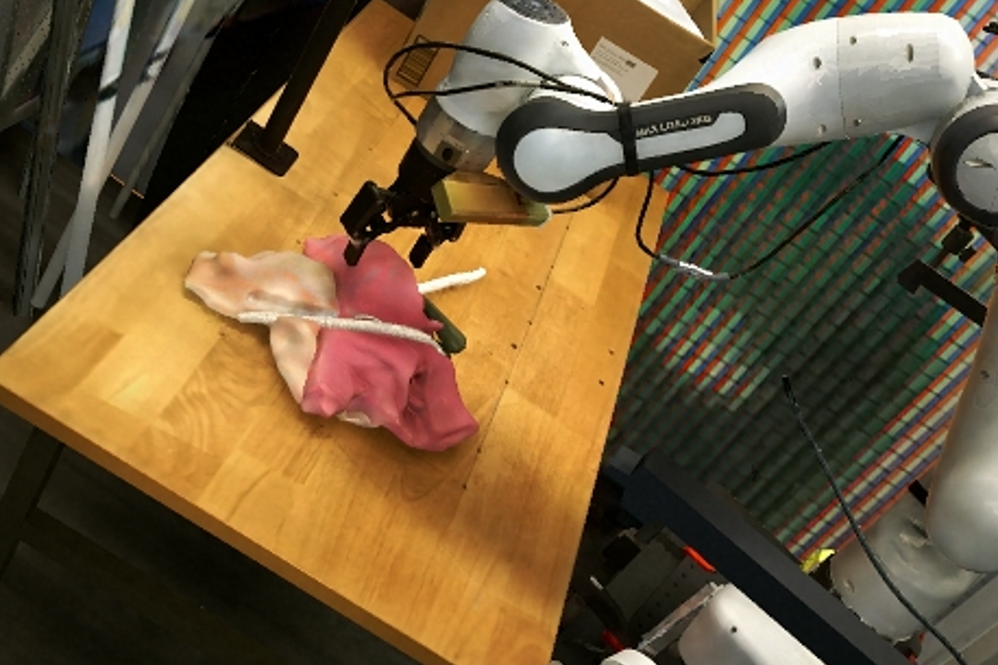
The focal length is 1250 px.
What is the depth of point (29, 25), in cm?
234.4
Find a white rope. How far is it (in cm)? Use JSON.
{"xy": [356, 328], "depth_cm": 132.3}
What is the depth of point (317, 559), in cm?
116.3
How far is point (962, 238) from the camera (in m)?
1.516
